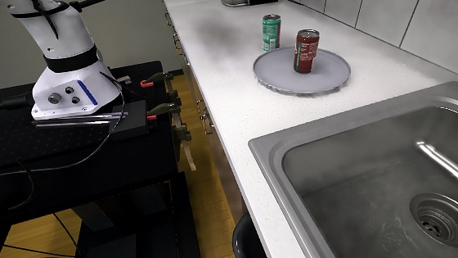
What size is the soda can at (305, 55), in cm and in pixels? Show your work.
Actual size ≈ 11.4 cm
Opposite edges: (303, 74), (308, 29)
Size in pixels = sqrt((308 - 303)^2 + (74 - 29)^2) = 45 px
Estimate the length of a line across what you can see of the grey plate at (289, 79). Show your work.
Actual size ≈ 26.6 cm
Opposite edges: (252, 69), (350, 69)
Size in pixels = 350 - 252 = 98 px
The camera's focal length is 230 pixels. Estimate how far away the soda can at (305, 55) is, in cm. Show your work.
Depth = focal length * actual size / size in pixels = 230 * 11.4 / 45 = 58.3 cm
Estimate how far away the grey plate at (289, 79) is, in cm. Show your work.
Depth = focal length * actual size / size in pixels = 230 * 26.6 / 98 = 62.4 cm
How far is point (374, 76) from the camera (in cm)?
61.8
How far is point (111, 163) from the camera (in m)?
0.55
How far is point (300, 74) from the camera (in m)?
0.64
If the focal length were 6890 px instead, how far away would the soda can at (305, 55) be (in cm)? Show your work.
Depth = focal length * actual size / size in pixels = 6890 * 11.4 / 45 = 1745.5 cm
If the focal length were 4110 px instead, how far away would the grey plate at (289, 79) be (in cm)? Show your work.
Depth = focal length * actual size / size in pixels = 4110 * 26.6 / 98 = 1115.6 cm
